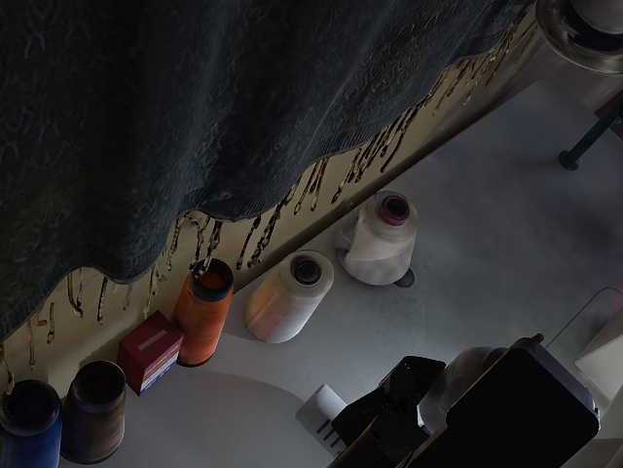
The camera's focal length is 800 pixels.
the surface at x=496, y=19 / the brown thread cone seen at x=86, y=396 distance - 40.7 centimeters
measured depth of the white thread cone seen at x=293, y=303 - 64.9 centimeters
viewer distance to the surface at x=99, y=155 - 33.4 centimeters
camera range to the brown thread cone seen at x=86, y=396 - 52.3 centimeters
